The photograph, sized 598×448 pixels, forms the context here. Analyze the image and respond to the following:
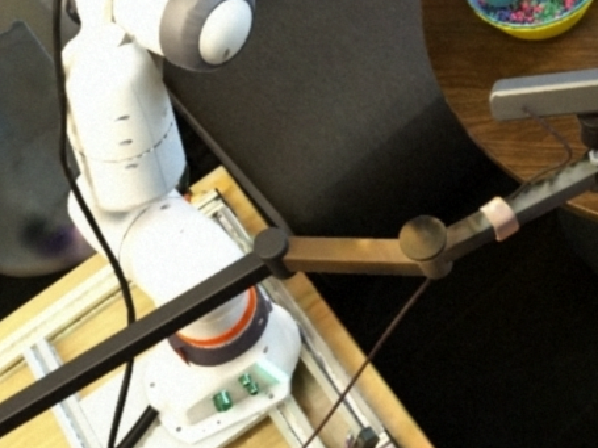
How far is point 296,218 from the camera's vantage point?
7.905ft

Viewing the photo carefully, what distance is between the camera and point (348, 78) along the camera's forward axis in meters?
2.47

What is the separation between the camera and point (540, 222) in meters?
2.67

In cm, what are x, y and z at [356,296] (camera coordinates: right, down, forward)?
(12.2, 15.3, 273.4)

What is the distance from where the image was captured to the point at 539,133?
1.56m

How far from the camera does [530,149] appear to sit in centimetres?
155.4

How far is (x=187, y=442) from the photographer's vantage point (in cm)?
170.8

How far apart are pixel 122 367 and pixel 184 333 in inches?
11.48

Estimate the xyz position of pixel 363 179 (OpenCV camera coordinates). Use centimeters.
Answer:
(12.2, -8.5, 244.9)

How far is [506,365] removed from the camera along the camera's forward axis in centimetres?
255.4

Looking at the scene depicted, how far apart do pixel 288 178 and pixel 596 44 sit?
923 mm

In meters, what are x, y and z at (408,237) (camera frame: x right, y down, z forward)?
(0.097, 0.012, 1.153)

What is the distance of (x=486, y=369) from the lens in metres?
2.56

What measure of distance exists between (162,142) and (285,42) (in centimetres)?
129.5

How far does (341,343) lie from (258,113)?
0.85 metres

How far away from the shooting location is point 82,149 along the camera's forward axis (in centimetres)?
129.2

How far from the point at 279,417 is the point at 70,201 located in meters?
0.42
